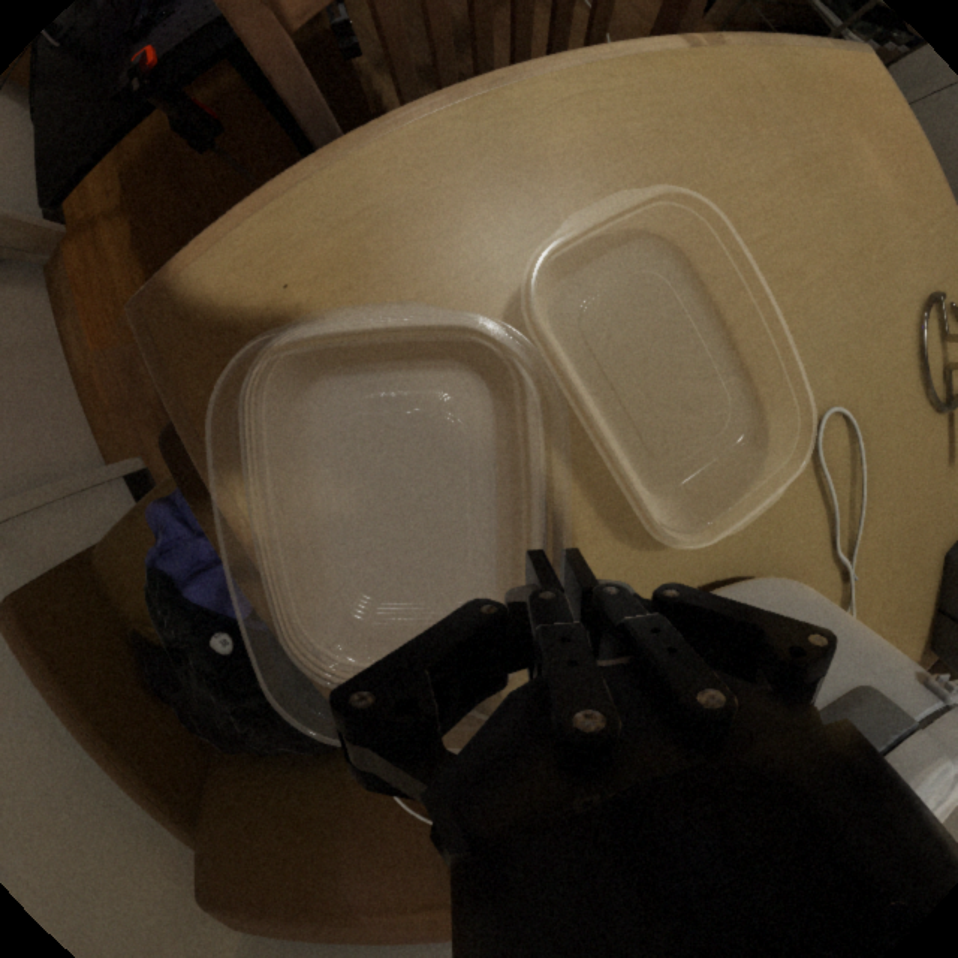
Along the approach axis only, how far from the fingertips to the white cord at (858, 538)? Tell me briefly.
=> Looks like 10.1 centimetres.
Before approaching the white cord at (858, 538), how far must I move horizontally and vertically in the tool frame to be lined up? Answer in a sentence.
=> Move 32.6 centimetres to the right and 4.3 centimetres down.
